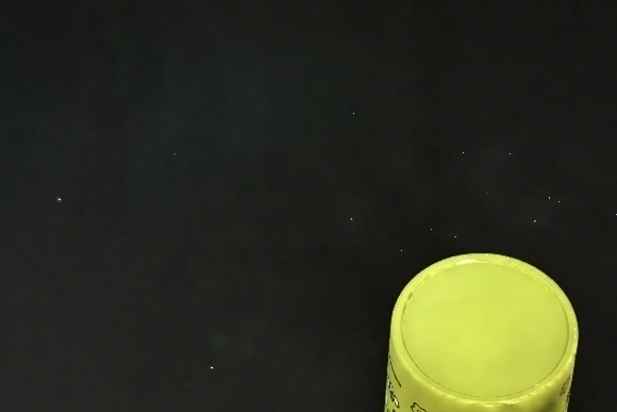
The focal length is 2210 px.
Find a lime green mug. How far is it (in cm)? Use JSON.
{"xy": [515, 343], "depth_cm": 98.4}
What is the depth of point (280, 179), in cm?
112.6
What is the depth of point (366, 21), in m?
1.159
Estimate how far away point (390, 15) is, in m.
1.161
